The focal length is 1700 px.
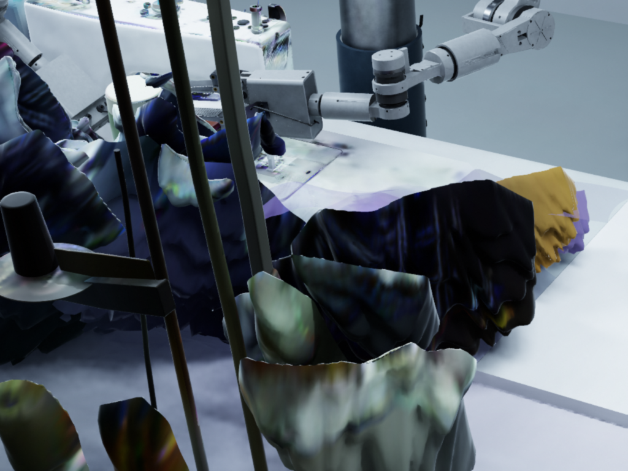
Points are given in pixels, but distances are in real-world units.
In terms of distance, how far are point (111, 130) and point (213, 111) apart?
0.170 m

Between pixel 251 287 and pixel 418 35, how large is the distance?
1.186m

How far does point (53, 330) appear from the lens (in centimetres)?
230.1

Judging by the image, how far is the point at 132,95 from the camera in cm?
259.8

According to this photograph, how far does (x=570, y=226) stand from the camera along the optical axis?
7.576 ft

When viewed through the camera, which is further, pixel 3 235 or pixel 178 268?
pixel 178 268

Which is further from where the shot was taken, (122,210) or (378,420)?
(122,210)

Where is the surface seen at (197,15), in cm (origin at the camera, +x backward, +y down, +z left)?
(-268.5, -34.8, 18.3)

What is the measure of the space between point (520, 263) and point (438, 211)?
0.132m

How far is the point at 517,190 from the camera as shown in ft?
7.533

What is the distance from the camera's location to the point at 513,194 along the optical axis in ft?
7.270

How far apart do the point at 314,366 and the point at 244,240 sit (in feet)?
1.521

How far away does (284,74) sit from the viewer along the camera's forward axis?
8.190 feet

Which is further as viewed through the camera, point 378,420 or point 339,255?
point 339,255

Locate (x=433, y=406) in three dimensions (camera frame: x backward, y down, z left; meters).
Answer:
(-1.844, 0.186, -0.130)

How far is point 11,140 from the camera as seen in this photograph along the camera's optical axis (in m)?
2.049

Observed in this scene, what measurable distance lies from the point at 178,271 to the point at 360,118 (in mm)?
400

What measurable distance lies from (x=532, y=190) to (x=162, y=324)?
530mm

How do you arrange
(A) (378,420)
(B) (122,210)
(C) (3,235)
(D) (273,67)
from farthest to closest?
(D) (273,67) > (B) (122,210) > (C) (3,235) > (A) (378,420)

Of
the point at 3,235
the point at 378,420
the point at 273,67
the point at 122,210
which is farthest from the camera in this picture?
the point at 273,67

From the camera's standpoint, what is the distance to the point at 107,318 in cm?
229.0

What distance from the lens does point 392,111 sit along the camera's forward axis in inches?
95.65

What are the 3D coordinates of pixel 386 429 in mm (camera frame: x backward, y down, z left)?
(-1822, 208, -77)
